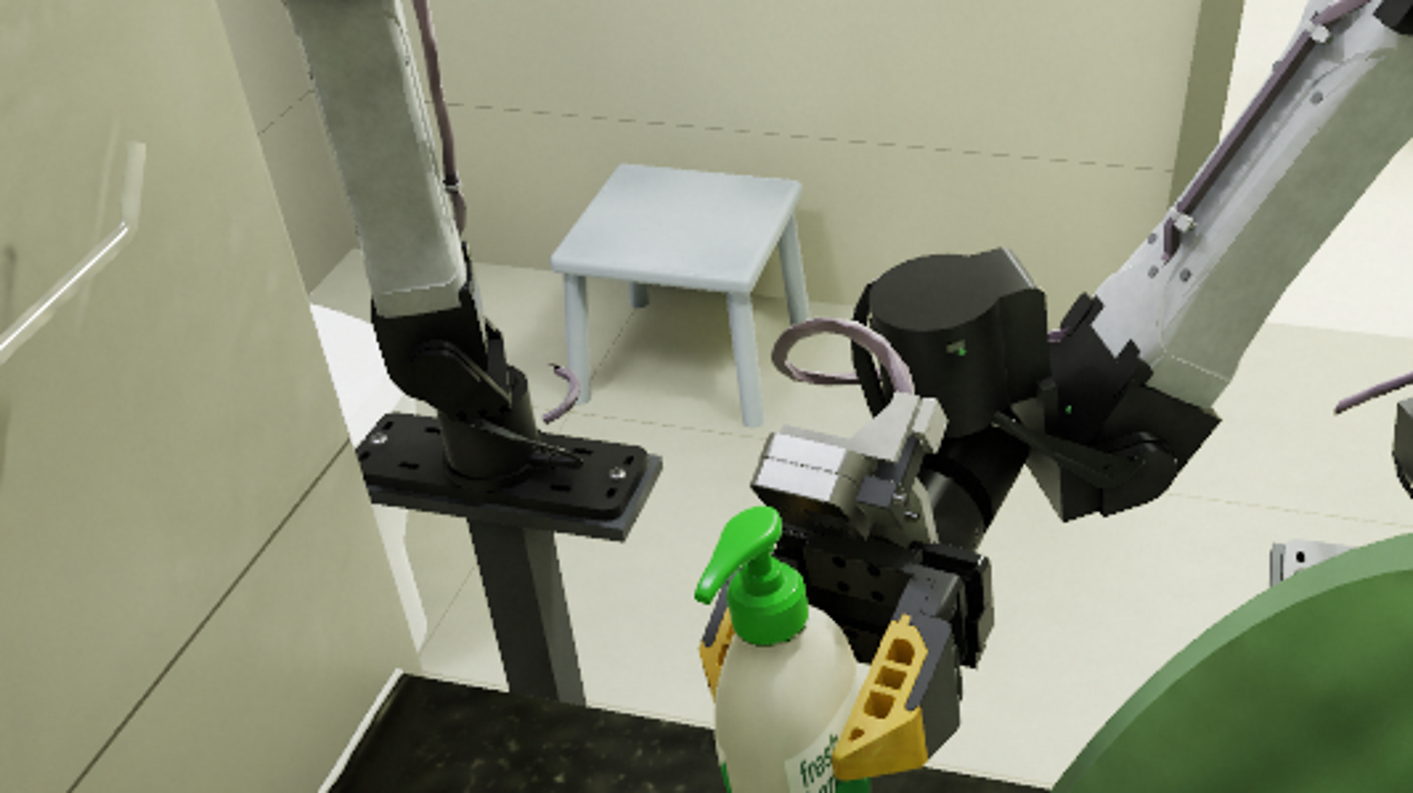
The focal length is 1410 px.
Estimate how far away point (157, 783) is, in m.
0.646
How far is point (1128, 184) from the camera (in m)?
2.230
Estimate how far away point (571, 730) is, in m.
0.820
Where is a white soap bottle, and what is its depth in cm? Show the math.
Position in the image: (783, 754)
Edges: (718, 753), (837, 744)
Span in the image = sqrt((837 - 718)^2 + (753 - 744)^2) = 119 px
True span ≈ 4.6 cm
Depth = focal length * true span / span in the image = 1410 * 4.6 / 119 = 54.5 cm
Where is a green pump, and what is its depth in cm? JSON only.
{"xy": [767, 600], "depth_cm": 50.4}
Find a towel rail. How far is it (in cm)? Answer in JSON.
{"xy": [3, 343], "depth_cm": 45.3}
